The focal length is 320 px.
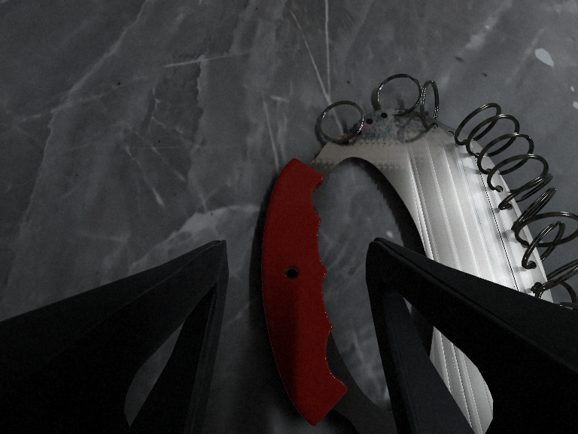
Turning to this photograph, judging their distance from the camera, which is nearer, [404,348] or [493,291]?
[493,291]

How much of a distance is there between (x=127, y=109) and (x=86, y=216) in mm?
64

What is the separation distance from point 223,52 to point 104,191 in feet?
0.346

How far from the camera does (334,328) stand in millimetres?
145

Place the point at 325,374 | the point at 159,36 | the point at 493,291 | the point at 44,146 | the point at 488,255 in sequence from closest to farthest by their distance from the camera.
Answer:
the point at 493,291, the point at 325,374, the point at 488,255, the point at 44,146, the point at 159,36

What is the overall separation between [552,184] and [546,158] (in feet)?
0.051

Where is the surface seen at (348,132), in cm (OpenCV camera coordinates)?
(3.2, -4.5, 17.2)

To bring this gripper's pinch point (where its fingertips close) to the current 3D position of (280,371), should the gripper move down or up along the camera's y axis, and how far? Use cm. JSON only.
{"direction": "down", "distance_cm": 4.8}

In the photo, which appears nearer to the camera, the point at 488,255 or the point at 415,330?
the point at 415,330

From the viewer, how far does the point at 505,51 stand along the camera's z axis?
0.196 metres

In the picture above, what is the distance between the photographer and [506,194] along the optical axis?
0.158 m

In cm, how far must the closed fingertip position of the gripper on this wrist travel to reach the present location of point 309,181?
6.4

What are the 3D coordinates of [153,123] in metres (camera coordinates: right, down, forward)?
(-0.074, -0.051, 0.177)

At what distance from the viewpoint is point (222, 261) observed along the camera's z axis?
0.097m

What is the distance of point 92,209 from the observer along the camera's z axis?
0.528 ft

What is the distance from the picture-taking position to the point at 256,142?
6.86 inches

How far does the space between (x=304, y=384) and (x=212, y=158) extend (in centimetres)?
11.6

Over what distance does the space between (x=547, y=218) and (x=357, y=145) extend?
0.103 metres

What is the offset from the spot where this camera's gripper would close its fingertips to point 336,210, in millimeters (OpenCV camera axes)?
(22, -17, 61)

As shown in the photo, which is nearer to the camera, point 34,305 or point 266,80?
point 34,305

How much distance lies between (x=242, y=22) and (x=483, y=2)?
0.157m

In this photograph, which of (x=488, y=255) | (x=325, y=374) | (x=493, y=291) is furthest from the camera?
(x=488, y=255)

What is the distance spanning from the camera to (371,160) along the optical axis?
16.6 cm

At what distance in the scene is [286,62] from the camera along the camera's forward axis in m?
0.191

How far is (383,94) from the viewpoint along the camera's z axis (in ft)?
0.608

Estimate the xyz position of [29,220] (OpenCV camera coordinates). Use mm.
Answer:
(-128, 2, 159)

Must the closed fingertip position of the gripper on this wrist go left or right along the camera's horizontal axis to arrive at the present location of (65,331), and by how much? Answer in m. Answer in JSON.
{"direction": "left", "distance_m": 0.030}
